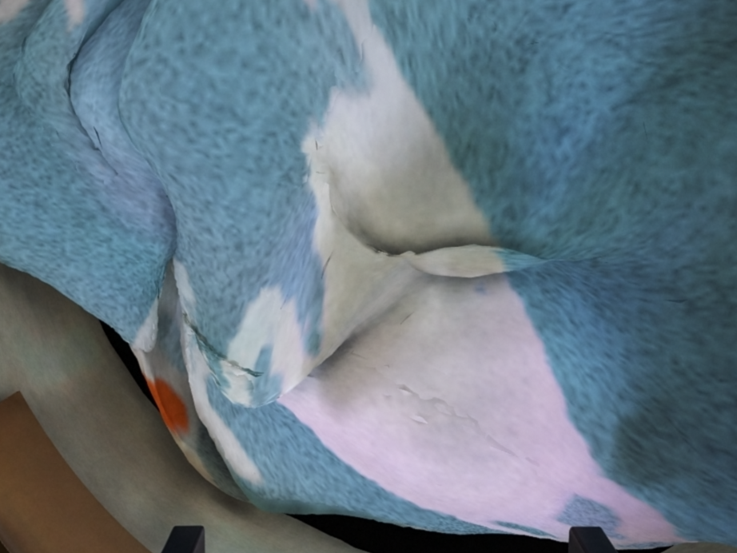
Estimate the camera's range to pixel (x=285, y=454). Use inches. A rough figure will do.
11
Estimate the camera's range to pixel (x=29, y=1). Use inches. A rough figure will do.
9
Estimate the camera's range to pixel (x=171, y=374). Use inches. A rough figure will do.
12
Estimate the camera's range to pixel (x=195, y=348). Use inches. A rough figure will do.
11
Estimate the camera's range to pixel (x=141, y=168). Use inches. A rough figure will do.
10
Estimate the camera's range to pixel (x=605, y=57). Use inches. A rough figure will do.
7
